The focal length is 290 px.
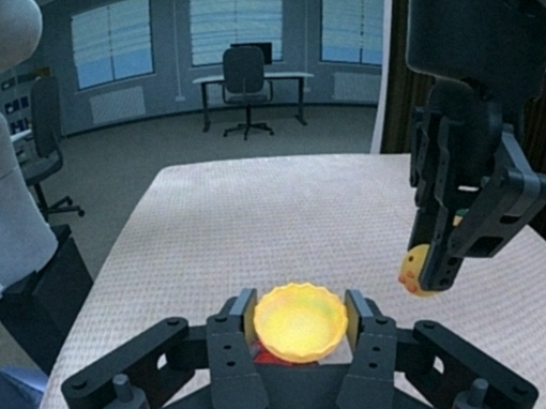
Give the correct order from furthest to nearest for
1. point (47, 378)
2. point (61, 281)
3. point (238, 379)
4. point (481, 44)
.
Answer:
point (47, 378), point (61, 281), point (481, 44), point (238, 379)

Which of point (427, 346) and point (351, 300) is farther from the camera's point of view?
point (351, 300)

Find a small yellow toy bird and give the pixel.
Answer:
[413, 272]

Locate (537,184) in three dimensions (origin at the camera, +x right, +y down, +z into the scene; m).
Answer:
(0.097, -0.011, 0.077)

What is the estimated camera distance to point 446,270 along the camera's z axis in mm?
145

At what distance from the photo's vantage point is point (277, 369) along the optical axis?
0.248ft

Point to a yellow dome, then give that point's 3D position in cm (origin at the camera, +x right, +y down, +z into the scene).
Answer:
(302, 335), at (1.5, 6.9, 14.4)

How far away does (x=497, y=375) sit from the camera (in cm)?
5.7

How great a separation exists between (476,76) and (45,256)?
49.9cm

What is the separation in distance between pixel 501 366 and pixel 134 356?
0.380ft

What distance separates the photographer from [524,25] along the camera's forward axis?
0.237 feet

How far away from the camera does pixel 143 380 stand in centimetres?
7.6

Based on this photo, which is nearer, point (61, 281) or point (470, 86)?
point (470, 86)

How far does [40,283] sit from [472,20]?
1.661 feet

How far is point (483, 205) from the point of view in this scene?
9.7 centimetres

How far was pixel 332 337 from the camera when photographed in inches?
5.47

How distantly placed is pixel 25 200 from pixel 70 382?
40.0 centimetres

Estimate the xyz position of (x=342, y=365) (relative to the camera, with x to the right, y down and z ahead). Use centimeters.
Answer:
(2.1, 4.8, 7.7)

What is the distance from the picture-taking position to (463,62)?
93 mm
